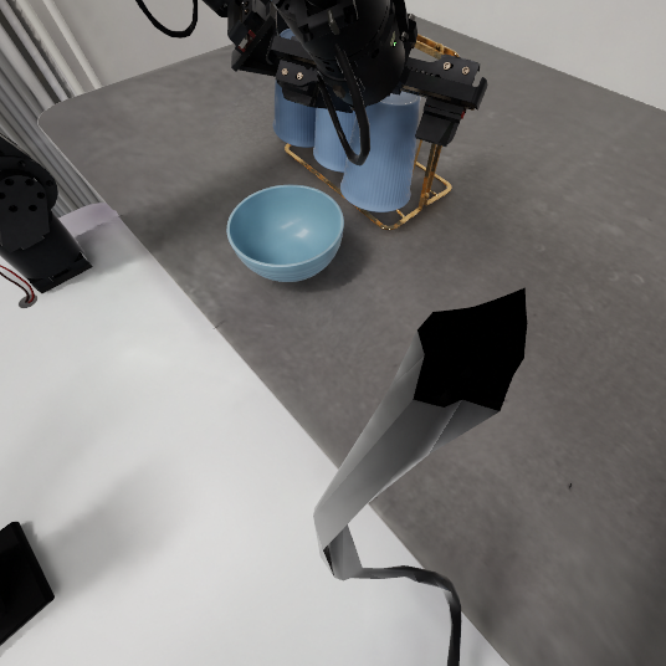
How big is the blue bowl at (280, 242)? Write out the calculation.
Real span ≈ 11.6 cm
Edges: (227, 233), (342, 233)
Span in pixels = 342 - 227 = 115 px
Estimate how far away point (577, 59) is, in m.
0.66
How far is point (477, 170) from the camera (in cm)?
51.2
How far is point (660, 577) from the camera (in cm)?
25.6
